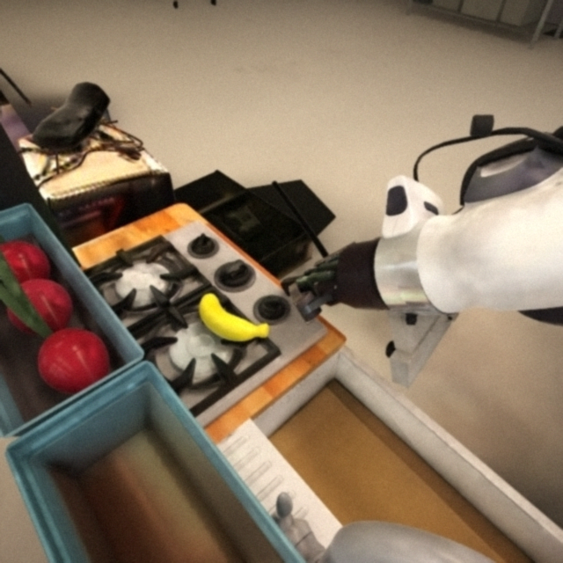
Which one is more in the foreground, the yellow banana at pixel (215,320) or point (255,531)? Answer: Point (255,531) is nearer the lens.
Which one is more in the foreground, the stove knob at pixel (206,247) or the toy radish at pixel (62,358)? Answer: The toy radish is nearer the lens.
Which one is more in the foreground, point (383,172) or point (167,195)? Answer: Point (167,195) is nearer the lens.
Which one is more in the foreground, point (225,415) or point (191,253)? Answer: Point (225,415) is nearer the lens.
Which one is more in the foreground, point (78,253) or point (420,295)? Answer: Point (420,295) is nearer the lens.
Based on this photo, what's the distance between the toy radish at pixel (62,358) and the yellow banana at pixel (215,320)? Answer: 17.7 cm or so.
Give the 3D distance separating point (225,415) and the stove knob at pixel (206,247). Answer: Around 25.5 cm, point to point.
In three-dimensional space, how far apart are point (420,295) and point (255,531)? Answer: I'd say 21.6 cm.
